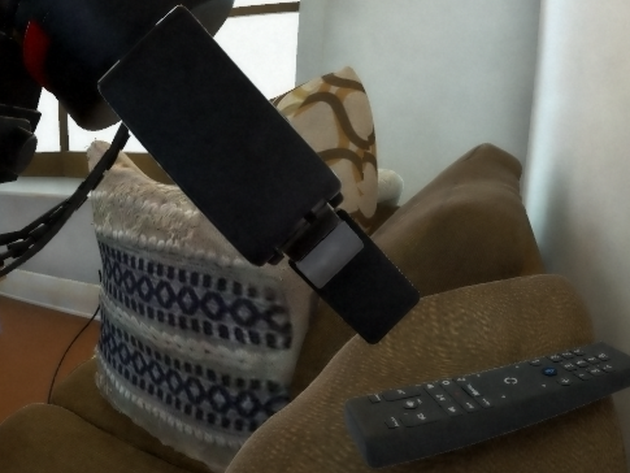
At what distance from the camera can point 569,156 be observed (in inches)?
31.79

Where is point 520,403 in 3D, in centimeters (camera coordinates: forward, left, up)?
(21.0, -9.8, -8.3)

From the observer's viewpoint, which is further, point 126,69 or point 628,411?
point 628,411

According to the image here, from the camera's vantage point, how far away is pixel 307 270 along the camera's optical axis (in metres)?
0.120

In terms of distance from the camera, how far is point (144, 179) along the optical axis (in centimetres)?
73.9

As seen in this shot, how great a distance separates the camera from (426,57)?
55.08 inches

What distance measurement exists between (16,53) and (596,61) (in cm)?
77.3

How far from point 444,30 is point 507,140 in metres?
0.405

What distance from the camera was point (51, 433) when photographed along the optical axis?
72.9cm

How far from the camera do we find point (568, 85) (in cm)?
84.2

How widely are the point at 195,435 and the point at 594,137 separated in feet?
2.503

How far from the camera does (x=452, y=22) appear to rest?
52.77 inches

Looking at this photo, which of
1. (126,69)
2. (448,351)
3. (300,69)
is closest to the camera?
(126,69)

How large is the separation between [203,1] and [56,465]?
787 mm

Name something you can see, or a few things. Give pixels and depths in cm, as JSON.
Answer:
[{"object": "dark gray remote control", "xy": [450, 403], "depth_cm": 21.6}]

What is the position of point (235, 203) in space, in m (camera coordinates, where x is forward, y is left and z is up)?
(0.102, 0.017, 0.007)

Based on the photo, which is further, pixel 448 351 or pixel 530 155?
pixel 530 155

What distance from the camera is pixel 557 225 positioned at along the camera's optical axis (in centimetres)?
87.3
